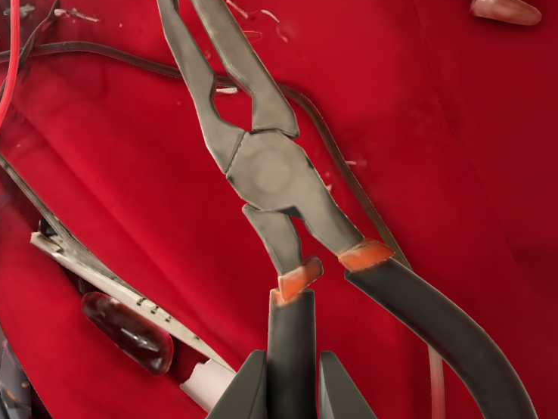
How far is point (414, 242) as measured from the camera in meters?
0.21

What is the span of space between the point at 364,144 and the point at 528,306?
10.0 cm

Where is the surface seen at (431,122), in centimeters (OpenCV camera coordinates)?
(6.9, -3.9, 20.9)

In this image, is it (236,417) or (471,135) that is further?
(471,135)

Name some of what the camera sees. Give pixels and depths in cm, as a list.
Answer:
- needle nose pliers [464, 345]: 10.3 cm
- small pink cap [487, 7]: 19.5 cm

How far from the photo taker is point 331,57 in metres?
0.22

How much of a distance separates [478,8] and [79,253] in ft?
0.68

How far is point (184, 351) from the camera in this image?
0.738 feet

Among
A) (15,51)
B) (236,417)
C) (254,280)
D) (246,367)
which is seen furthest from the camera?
(15,51)

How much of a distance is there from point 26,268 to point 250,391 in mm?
173

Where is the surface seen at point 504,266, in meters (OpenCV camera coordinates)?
(0.099, 0.025, 0.203)

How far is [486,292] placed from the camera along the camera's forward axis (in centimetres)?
20.4

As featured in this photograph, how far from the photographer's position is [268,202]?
9.9cm

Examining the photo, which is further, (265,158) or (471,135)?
(471,135)

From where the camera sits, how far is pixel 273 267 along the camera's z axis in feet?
0.60

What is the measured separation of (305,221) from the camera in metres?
0.10

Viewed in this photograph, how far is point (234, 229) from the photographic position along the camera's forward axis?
0.19 meters
